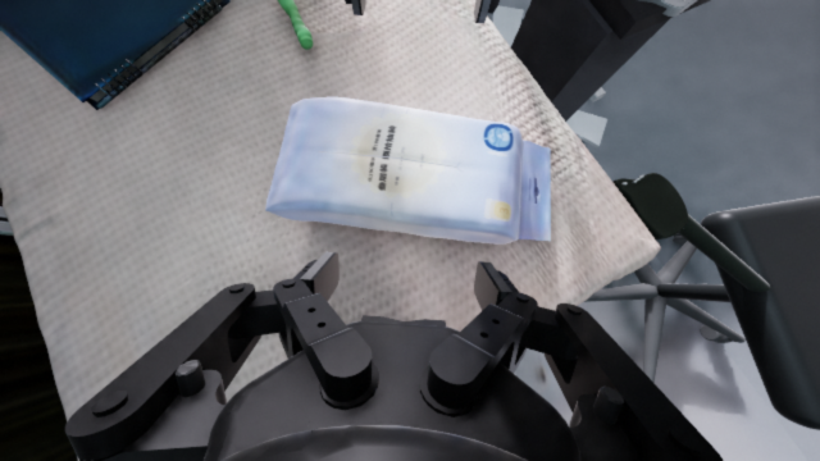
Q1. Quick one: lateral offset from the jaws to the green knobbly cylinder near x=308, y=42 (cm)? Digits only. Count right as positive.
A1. -12.6

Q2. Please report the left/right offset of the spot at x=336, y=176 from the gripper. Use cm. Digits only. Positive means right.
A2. -6.2

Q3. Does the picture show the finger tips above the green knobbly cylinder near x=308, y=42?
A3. no

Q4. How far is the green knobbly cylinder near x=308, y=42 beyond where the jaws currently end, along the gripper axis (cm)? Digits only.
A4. 20.0

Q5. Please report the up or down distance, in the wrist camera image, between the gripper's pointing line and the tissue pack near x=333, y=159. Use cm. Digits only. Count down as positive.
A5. -6.6

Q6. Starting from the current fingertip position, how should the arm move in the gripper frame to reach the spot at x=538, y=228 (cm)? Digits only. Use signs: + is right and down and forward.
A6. 12.8, 0.0, 9.1

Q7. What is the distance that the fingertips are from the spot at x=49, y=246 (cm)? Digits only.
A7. 38.6

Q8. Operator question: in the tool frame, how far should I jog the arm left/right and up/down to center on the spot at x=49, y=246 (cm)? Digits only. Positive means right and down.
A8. -37.6, 2.1

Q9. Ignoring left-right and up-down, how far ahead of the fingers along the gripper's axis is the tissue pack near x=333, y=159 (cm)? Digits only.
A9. 7.0

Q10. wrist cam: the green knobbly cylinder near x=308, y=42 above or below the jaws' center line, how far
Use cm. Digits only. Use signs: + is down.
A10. -20.1

